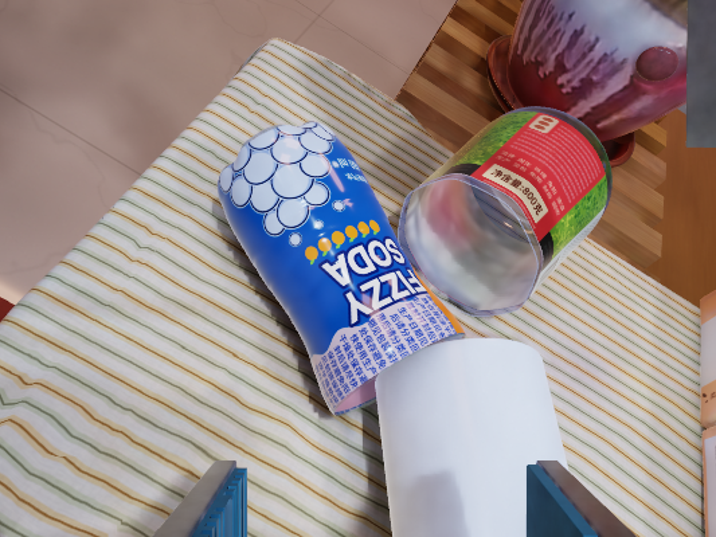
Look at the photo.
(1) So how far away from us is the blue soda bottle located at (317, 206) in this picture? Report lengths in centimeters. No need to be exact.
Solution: 28 centimeters.
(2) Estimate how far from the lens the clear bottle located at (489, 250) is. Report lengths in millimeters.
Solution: 406 millimeters.
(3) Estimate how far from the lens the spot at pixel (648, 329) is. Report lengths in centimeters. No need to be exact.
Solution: 43 centimeters.
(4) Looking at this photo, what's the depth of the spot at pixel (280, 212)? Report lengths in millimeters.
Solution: 282 millimeters.
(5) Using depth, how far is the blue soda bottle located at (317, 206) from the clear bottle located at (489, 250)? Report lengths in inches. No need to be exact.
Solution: 6 inches.
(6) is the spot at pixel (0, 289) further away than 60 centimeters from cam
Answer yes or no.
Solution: Yes.
